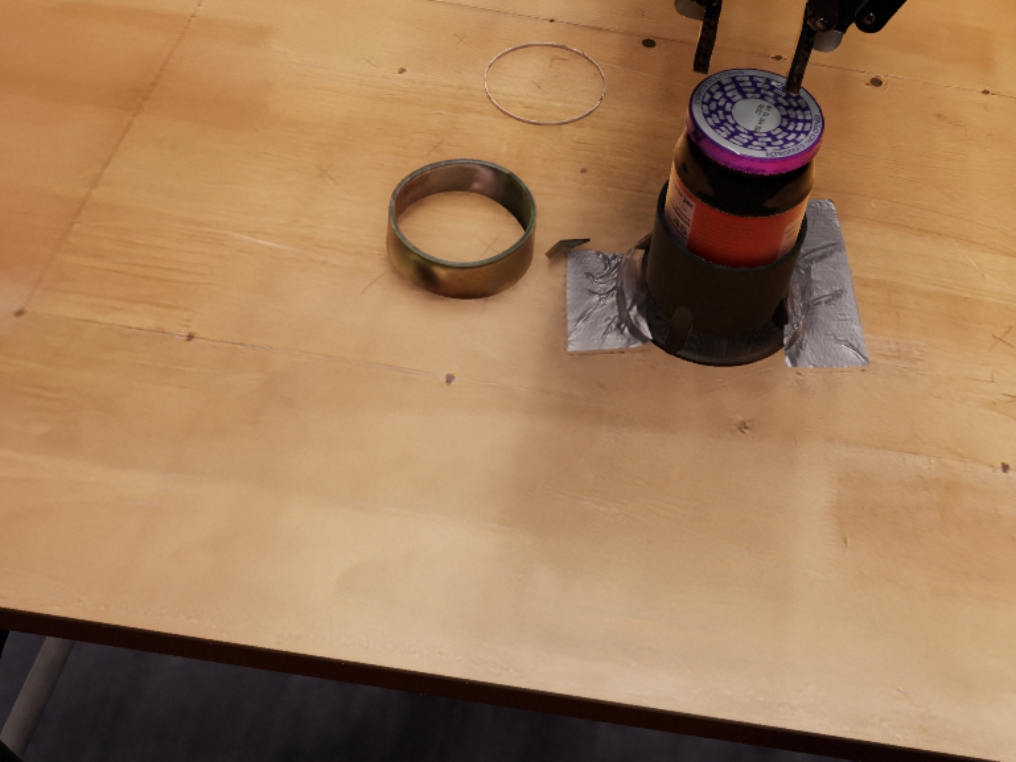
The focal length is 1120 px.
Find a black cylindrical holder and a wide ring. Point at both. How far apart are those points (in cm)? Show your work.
Black cylindrical holder: pixel (695, 313), depth: about 59.5 cm
Wide ring: pixel (476, 279), depth: about 60.4 cm
Offset in the image plane: about 11.9 cm
Depth offset = 60.4 - 59.5 = 0.9 cm
Straight-line distance = sqrt(offset in the image plane^2 + depth offset^2) = sqrt(11.9^2 + 0.9^2) = 11.9 cm
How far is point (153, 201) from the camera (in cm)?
63.3
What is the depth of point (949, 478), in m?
0.577
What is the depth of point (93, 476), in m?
0.523
